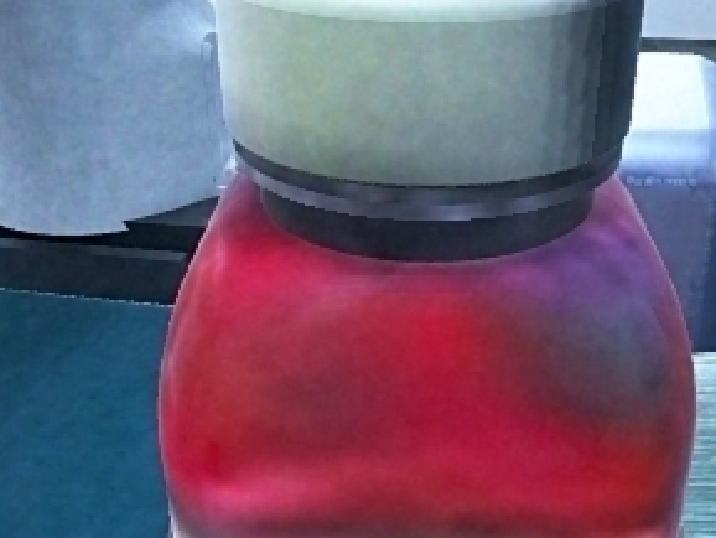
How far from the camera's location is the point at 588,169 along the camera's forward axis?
94mm

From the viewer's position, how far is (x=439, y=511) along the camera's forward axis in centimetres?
9.5

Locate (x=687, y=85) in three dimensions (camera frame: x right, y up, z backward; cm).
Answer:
(21.1, 11.7, -61.7)

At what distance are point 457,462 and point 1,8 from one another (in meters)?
0.45

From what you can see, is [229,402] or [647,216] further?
[647,216]

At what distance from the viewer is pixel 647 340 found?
3.60 inches

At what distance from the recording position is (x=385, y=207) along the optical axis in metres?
0.09

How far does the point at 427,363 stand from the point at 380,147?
0.066 feet

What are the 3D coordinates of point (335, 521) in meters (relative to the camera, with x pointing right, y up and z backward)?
(-0.002, -0.025, -0.096)

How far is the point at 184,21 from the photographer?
50.6cm

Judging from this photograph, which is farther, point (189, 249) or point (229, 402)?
point (189, 249)

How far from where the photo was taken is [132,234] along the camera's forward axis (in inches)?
20.07

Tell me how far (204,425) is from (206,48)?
0.44m

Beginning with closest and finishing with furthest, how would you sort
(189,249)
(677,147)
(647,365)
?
1. (647,365)
2. (189,249)
3. (677,147)

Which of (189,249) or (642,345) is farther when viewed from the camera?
(189,249)

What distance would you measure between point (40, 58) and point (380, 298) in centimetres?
43.2

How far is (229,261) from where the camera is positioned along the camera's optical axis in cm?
9.8

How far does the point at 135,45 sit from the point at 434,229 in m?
0.43

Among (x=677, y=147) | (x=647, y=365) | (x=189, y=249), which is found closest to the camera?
(x=647, y=365)

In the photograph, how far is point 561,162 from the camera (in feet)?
0.29

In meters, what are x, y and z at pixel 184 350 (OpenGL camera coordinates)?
(-0.017, -0.008, -0.096)

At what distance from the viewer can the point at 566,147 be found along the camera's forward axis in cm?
8.8

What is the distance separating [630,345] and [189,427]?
43mm
